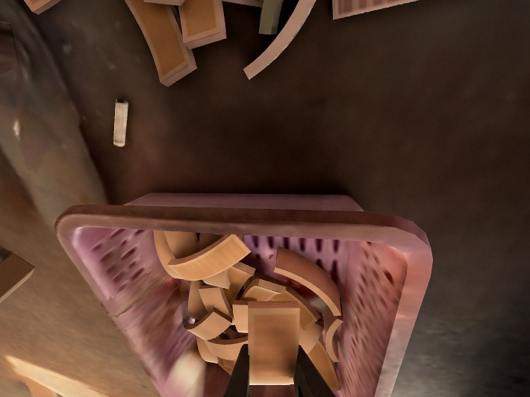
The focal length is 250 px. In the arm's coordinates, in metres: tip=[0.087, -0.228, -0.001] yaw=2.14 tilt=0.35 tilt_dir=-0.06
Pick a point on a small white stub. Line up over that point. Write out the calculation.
Small white stub: pixel (119, 112)
Where the gripper would land: (286, 232)
Gap right in the picture ≈ -0.114 m
Gap up in the picture ≈ 0.085 m
Picture right, in the arm's axes = (cos(yaw), sin(yaw)) = (cos(2.14), sin(2.14)) = (-0.539, 0.842)
Picture up, in the arm's axes = (-sin(yaw), cos(yaw)) = (-0.842, -0.539)
Move = gap right · picture right + gap up · picture up = -0.114 · (-0.539, 0.842) + 0.085 · (-0.842, -0.539) = (-0.010, -0.142) m
New position = tip + move = (0.087, -0.228) + (-0.010, -0.142) = (0.077, -0.370) m
Distance to move = √((-0.010)² + (-0.142)²) = 0.142 m
Already lined up (within 0.02 m)? 0.142 ≥ 0.02, so no
